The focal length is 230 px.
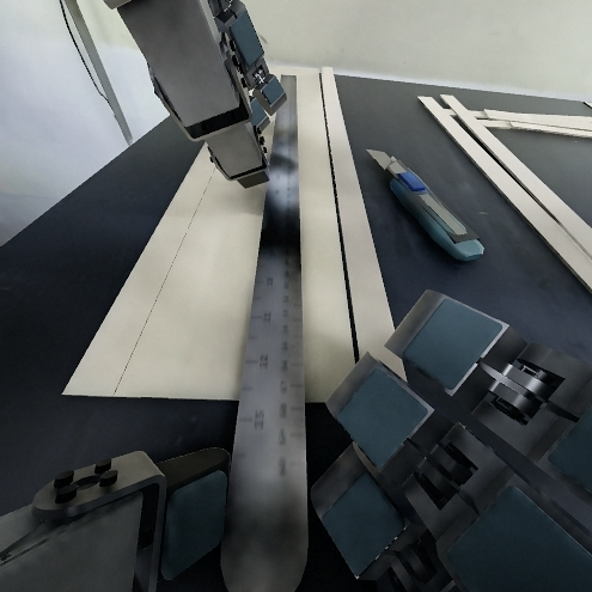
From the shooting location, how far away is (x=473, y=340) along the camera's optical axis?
61 millimetres

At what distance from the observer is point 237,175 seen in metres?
0.177

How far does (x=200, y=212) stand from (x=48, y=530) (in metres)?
0.190

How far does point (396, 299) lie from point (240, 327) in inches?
4.12

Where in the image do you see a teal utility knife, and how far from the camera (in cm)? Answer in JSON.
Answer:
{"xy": [456, 232], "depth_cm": 17.4}

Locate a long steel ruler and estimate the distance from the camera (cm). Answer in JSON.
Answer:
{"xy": [254, 569], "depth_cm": 7.3}

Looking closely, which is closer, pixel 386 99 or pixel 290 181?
pixel 290 181

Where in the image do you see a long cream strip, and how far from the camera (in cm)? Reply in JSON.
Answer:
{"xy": [591, 243], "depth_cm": 19.0}

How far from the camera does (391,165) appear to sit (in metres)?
0.231

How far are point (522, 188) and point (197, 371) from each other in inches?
13.78

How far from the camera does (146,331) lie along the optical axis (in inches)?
5.10

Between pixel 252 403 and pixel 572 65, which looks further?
pixel 572 65

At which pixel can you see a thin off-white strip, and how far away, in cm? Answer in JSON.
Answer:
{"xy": [563, 130], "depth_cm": 33.5}

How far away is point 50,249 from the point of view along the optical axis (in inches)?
6.49

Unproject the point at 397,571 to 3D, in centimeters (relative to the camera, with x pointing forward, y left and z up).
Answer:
(6.9, -3.1, -8.5)

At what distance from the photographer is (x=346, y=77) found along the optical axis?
1.517 feet

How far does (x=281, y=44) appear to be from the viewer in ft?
1.566

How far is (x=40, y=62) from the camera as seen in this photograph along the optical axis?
0.570 metres

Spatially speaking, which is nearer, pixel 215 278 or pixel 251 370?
pixel 251 370

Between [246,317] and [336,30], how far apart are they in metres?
0.634

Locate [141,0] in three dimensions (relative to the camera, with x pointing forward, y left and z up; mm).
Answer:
(88, 60, 115)
